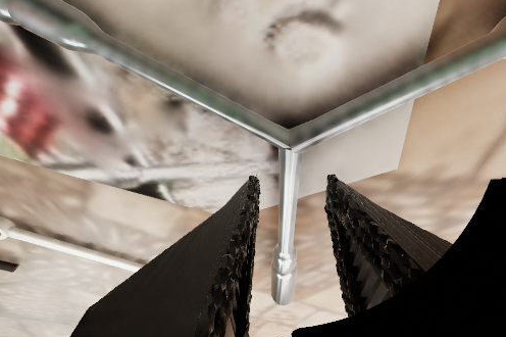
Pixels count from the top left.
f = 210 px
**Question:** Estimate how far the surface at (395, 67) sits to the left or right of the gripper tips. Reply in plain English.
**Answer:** About 4.5 centimetres to the right.

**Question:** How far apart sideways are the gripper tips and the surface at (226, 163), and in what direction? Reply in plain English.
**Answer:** My estimate is 3.7 centimetres to the left.

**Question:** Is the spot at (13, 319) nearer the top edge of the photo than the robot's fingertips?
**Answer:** No.

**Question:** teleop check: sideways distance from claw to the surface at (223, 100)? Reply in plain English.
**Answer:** 3.1 centimetres to the left, more or less.

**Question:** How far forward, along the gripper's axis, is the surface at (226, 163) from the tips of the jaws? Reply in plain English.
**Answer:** Approx. 1.9 centimetres.

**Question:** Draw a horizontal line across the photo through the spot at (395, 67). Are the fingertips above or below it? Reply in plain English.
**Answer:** In the photo, the fingertips are below the spot at (395, 67).

